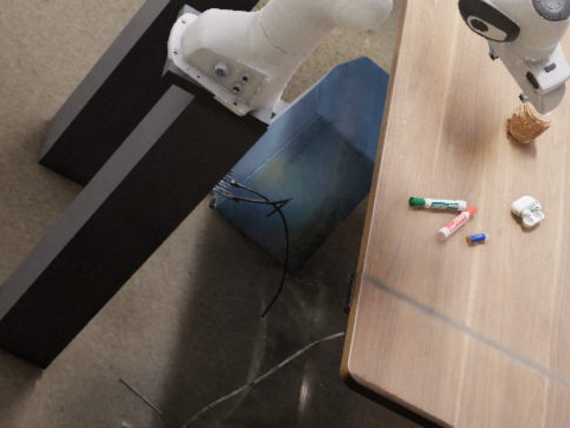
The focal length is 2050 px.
Operator: Can you tell how far point (352, 363) is from the camera in m? No need to be exact. Leave out the unit.
Robot: 3.4
Operator: the depth at point (480, 386) in m? No need to be exact. Leave out the unit.
Robot: 3.5
Operator: Depth to the red marker at (448, 227), please. (Unit: m) No need to be exact. Leave out the unit.
Robot: 3.6
